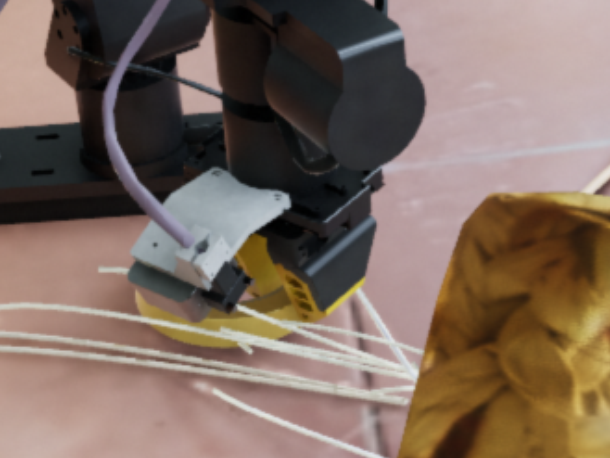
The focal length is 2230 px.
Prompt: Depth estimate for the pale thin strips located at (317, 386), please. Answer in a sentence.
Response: The depth of the pale thin strips located at (317, 386) is 1.18 metres.

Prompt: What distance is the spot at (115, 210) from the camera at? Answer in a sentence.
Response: The camera sees the spot at (115, 210) at a depth of 1.34 metres.

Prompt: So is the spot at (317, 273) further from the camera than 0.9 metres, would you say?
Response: Yes.

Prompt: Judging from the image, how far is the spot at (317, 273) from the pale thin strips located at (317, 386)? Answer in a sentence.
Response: As the crow flies, the spot at (317, 273) to the pale thin strips located at (317, 386) is 0.06 metres.

